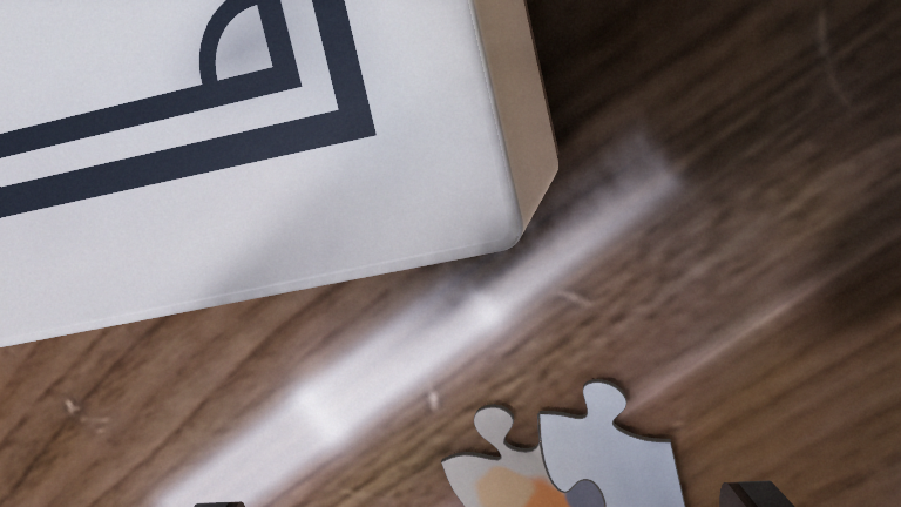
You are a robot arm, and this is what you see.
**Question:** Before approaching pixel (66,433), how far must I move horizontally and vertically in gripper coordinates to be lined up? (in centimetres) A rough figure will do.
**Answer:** left by 10; down by 1

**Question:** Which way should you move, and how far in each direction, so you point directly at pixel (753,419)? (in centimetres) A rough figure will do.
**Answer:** right by 6; up by 0

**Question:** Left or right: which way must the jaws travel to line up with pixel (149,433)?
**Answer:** left

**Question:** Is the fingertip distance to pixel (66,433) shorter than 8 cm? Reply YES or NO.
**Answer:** NO

